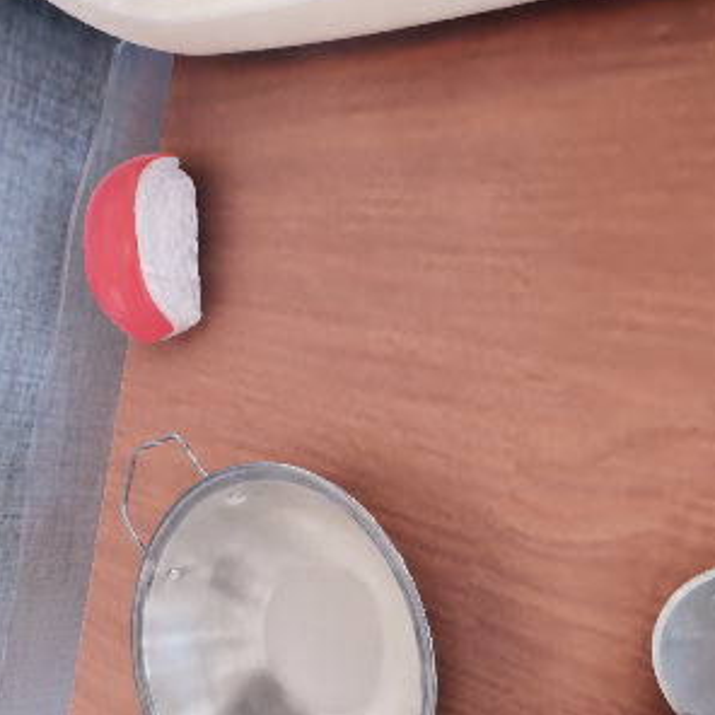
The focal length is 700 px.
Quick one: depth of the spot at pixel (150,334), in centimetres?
roughly 23.0 centimetres
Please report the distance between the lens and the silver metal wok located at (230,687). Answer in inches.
roughly 7.6 inches
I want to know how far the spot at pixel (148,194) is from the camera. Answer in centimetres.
roughly 22.4 centimetres
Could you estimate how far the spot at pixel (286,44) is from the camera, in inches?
roughly 8.8 inches
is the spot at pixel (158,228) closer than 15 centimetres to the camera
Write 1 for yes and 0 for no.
0
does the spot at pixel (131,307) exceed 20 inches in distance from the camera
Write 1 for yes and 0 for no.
0
